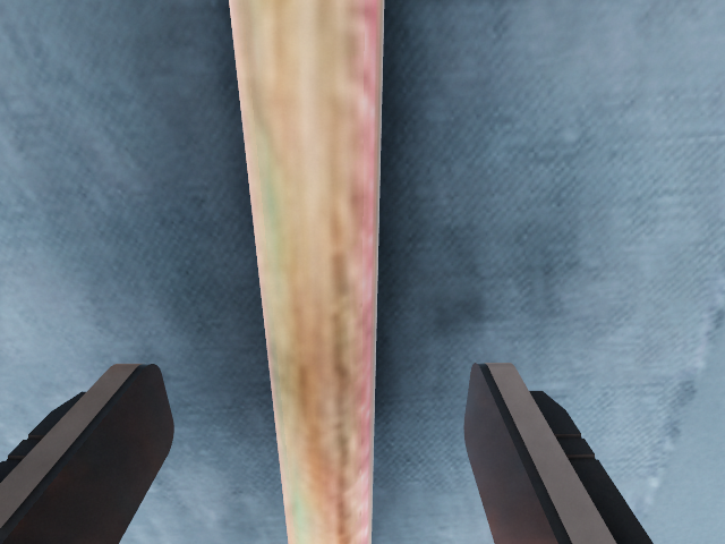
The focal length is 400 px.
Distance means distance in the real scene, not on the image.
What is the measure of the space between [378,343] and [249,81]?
0.074 meters

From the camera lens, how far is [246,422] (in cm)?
12.5

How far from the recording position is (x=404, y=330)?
11.1 centimetres

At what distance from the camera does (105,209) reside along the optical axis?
9.7 centimetres

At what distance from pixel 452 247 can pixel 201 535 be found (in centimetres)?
13.9

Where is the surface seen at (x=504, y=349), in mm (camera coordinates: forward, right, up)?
(114, 40, -22)

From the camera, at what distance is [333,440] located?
0.305ft

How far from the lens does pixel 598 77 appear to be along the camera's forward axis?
8.5 cm

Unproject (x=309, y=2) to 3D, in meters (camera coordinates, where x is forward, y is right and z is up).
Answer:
(0.058, -0.008, 0.039)

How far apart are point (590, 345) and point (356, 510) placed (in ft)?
0.260

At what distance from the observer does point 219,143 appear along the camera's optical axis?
0.091 m

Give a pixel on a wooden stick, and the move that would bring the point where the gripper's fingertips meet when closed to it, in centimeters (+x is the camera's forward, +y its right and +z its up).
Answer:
(313,272), offset (-0.6, 0.0, 2.7)

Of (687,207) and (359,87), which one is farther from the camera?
(687,207)

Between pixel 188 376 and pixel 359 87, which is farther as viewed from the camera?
pixel 188 376

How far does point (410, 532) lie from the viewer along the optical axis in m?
0.146

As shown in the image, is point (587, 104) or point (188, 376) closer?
point (587, 104)

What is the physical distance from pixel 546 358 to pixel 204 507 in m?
0.125

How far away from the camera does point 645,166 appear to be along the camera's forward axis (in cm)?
9.3
